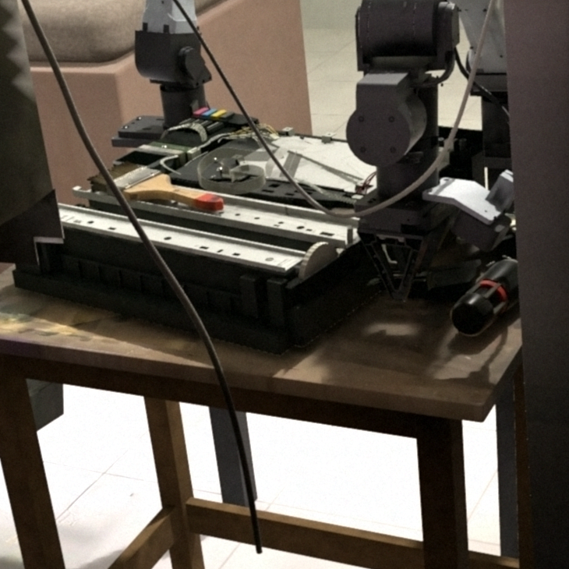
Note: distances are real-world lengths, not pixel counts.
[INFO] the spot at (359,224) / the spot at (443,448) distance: 0.22 m
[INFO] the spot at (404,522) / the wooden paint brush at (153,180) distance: 0.83 m
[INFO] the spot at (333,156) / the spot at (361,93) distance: 0.43 m
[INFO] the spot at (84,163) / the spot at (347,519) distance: 1.10 m
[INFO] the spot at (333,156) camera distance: 1.59 m
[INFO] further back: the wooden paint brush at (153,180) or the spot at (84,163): the spot at (84,163)
